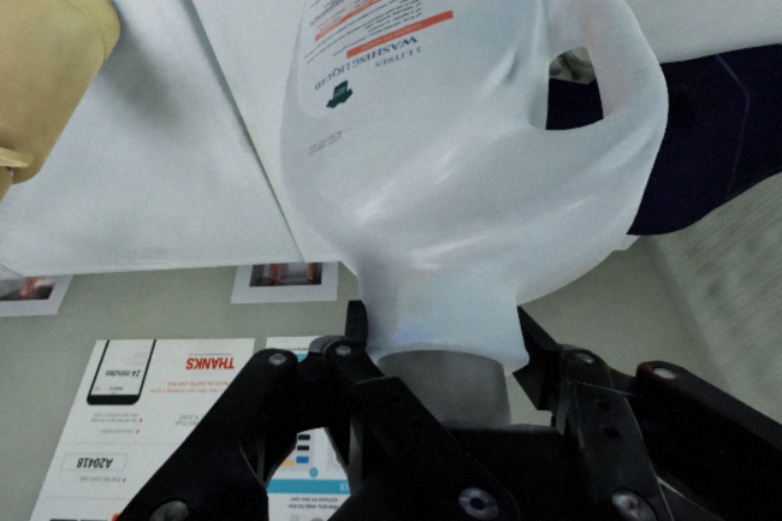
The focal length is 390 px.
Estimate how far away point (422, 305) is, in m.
0.13
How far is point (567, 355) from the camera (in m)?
0.11
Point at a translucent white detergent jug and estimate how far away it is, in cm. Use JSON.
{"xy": [407, 77], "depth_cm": 16.1}
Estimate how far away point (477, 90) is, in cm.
14.5
